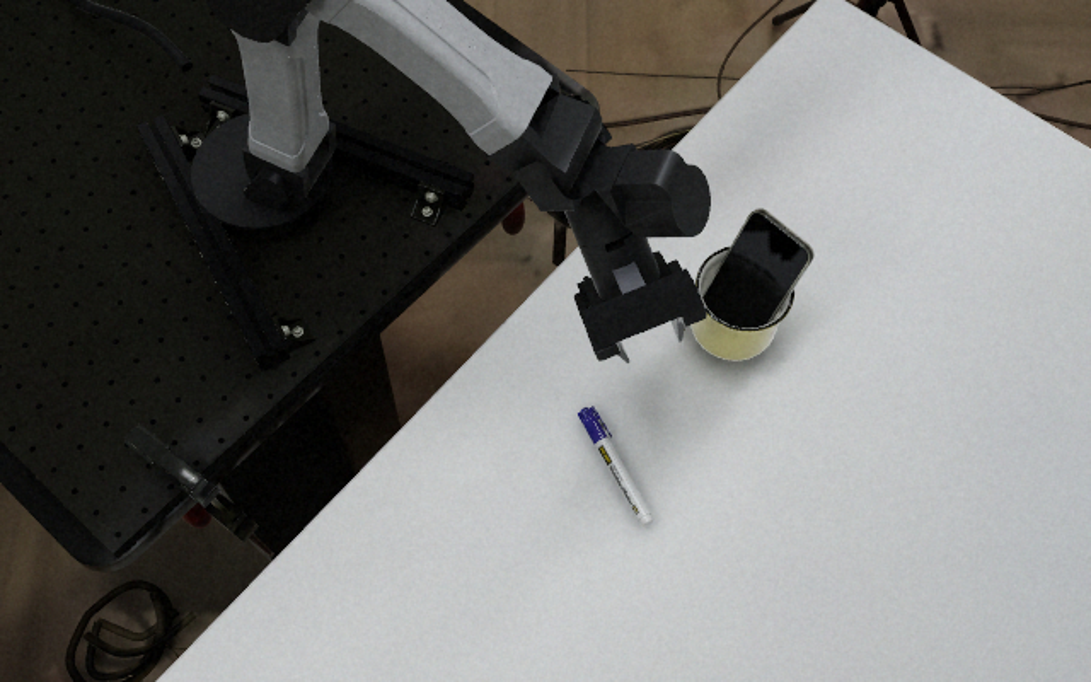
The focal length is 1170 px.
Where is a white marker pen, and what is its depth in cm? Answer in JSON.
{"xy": [602, 447], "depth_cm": 114.4}
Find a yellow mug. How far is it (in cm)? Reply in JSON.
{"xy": [754, 341], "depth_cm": 115.6}
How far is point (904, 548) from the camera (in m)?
1.121
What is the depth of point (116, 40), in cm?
127.6
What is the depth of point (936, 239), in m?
1.275
